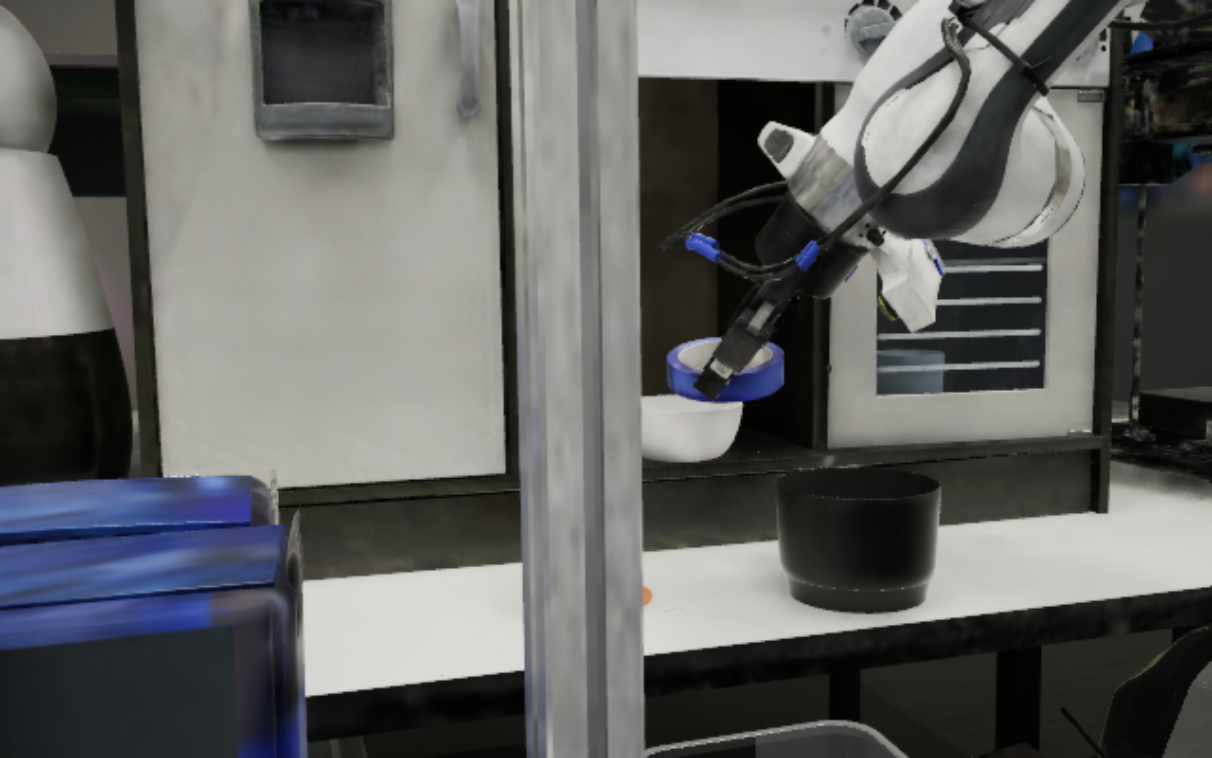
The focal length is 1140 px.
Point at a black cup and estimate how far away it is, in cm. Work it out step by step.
Pixel: (862, 544)
Edge pixels: (778, 540), (937, 540)
Span in pixels = 937 - 778 = 159 px
True span ≈ 11.8 cm
Depth = focal length · true span / span in pixels = 1140 · 11.8 / 159 = 84.6 cm
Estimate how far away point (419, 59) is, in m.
0.93
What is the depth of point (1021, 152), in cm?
69.2
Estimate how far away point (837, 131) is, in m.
0.82
